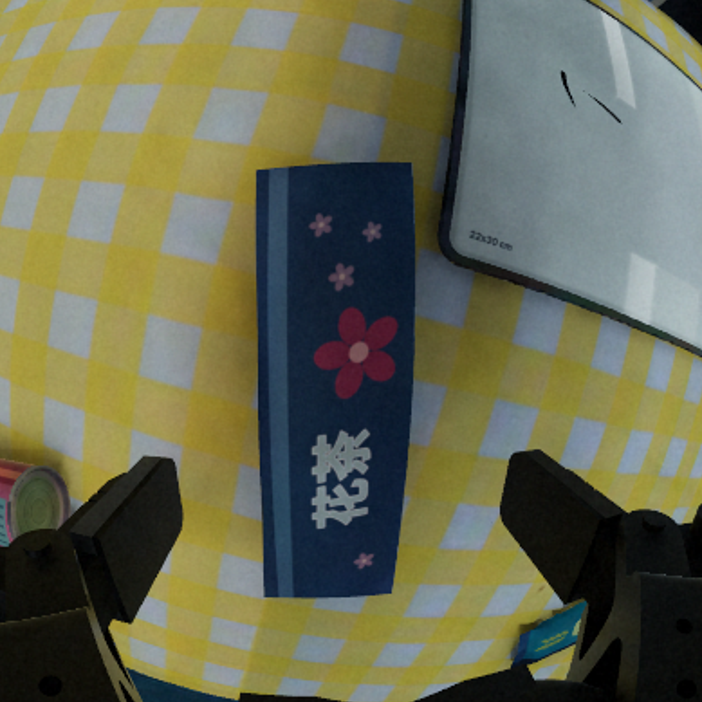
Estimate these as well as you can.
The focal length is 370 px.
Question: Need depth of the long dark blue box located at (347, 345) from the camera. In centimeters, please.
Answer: 11.6cm

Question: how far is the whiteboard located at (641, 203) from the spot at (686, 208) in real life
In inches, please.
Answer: 2.2in

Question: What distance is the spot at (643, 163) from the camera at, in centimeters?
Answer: 15.4cm

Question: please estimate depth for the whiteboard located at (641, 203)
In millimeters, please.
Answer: 157mm

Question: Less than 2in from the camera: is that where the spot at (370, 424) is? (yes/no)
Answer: No

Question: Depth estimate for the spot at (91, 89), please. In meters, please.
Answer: 0.123m

